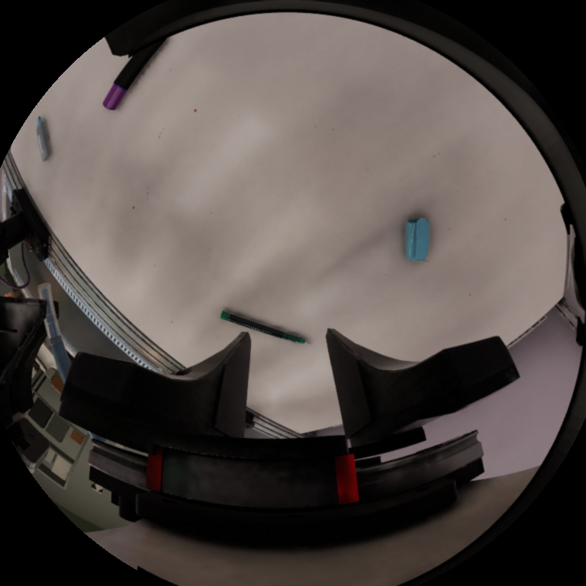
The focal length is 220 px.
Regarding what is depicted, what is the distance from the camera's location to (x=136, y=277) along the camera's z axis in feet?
0.866

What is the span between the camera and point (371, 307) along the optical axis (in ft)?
0.822

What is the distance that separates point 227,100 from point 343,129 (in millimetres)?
111

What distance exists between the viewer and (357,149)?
0.160 metres

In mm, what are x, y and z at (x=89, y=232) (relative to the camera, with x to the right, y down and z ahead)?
(-316, -94, 228)

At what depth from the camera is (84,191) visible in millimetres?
190

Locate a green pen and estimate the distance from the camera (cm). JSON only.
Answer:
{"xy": [232, 319], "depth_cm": 27.1}

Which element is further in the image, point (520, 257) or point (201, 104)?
point (520, 257)

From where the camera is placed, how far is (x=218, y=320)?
288 mm

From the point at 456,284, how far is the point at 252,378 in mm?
345

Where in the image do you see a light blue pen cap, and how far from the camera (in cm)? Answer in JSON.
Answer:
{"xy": [413, 249], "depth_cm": 19.1}

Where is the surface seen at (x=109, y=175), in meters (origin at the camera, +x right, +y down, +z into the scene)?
(-0.234, -0.149, 0.181)

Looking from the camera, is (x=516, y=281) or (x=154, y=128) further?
(x=516, y=281)

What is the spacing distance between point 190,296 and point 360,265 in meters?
0.216

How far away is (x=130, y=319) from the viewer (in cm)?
31.9

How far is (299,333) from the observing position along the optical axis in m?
0.285

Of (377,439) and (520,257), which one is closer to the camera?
(377,439)

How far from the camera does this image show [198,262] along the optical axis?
0.241 metres

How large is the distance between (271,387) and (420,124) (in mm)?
431
